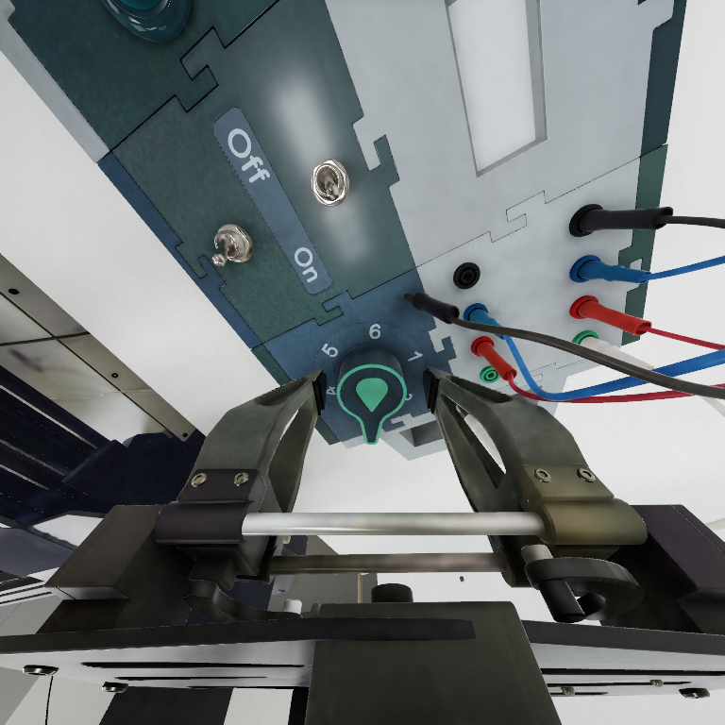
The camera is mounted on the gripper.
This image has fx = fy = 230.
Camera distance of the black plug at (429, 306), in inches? 3.9 in
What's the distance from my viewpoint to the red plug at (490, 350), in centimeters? 13.0 cm
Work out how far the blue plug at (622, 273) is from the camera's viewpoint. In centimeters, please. 10.0 cm
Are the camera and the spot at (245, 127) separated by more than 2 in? yep
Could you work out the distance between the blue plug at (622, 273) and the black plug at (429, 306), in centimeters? 8.7 cm
